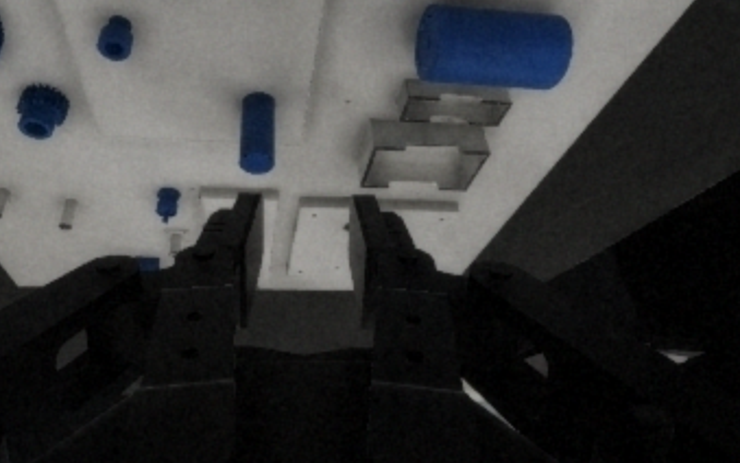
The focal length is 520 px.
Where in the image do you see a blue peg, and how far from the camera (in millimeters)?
[263, 103], 236 millimeters

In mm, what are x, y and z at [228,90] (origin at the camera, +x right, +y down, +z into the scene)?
(-70, -69, 234)

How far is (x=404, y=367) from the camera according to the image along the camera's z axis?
7.7 cm

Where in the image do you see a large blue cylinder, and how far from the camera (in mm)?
[487,51], 211 mm

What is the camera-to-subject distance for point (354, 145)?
1.001ft

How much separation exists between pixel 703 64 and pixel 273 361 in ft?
0.98

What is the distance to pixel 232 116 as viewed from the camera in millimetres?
251

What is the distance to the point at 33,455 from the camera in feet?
0.29

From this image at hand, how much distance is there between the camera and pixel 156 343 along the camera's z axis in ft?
0.25

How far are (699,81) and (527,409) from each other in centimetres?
27.0

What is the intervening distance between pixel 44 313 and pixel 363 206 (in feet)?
0.27

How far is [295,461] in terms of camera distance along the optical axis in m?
0.07

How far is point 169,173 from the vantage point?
309mm

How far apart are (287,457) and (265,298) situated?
18.05 inches

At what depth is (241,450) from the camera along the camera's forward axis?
0.07 meters

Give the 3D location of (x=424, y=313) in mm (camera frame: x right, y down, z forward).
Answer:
(7, 12, 89)
